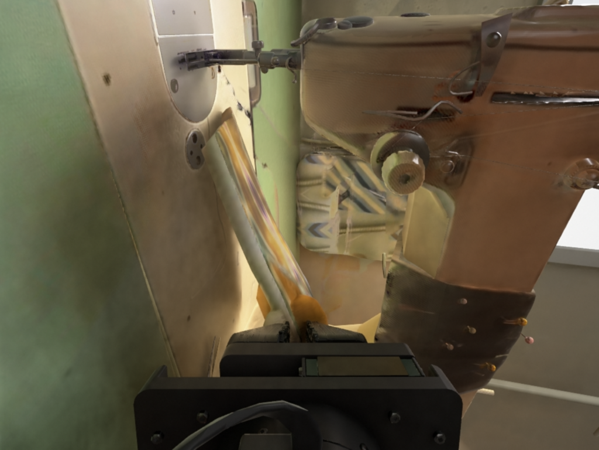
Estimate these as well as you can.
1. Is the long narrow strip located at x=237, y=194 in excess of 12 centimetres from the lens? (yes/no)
yes
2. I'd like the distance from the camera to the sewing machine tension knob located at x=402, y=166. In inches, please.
About 5.3 inches.
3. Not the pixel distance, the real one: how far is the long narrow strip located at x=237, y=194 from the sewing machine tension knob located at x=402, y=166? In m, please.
That's roughly 0.075 metres.
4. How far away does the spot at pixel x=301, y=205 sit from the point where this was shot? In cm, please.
I'd say 55.8 centimetres.
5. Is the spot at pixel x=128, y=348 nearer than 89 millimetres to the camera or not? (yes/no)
no
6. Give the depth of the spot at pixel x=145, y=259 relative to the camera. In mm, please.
It's about 166 millimetres away.
